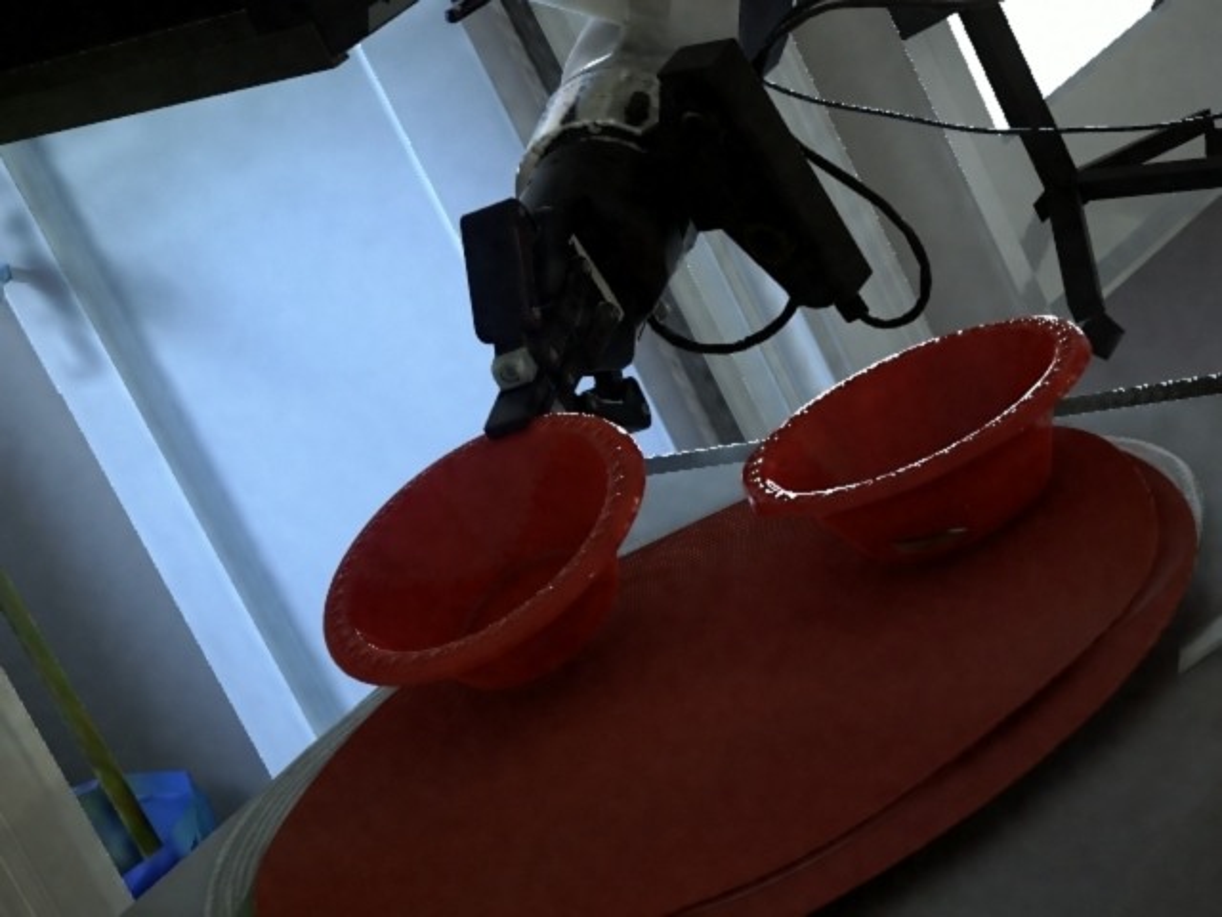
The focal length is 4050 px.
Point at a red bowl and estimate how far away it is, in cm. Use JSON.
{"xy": [963, 425], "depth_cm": 163.6}
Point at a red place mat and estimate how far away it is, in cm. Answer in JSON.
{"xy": [846, 870], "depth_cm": 136.1}
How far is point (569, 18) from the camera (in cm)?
307.7
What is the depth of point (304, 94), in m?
3.29
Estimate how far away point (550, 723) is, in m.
1.61
